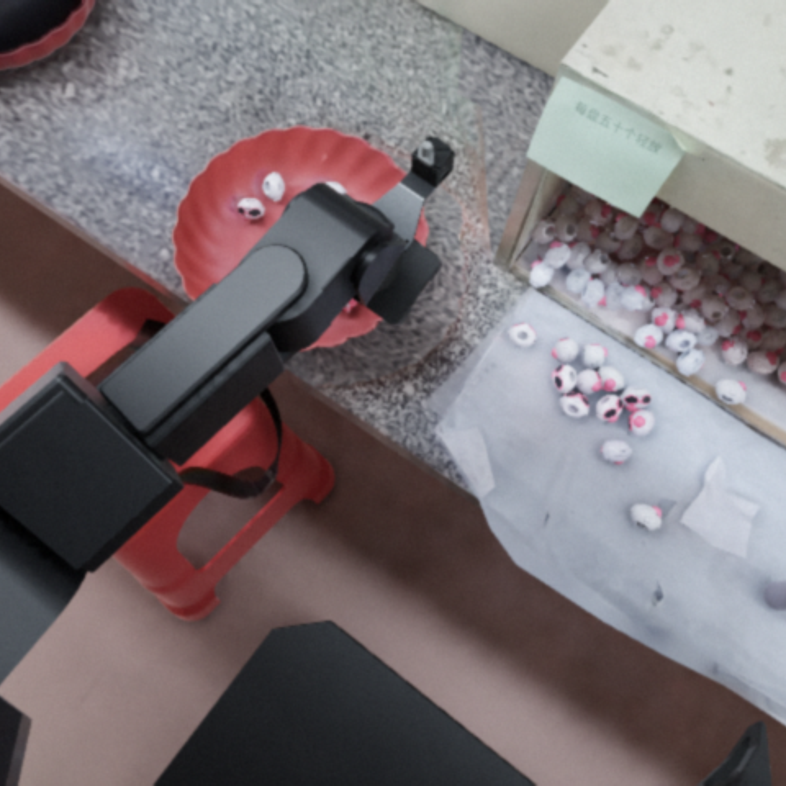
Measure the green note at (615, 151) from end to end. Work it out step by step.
Real size ~ 9.9 cm
Endpoints: (542, 115), (666, 177)
Size in the image = sqrt((666 - 542)**2 + (177 - 115)**2) = 139 px
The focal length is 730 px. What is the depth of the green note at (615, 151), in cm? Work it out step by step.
Depth = focal length * real size / size in the image = 730 * 9.9 / 139 = 52.0 cm
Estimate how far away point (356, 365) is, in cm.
73.4
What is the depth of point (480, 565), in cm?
136.8
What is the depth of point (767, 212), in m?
0.499
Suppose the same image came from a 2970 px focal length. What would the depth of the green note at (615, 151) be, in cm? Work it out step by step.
Depth = focal length * real size / size in the image = 2970 * 9.9 / 139 = 211.5 cm
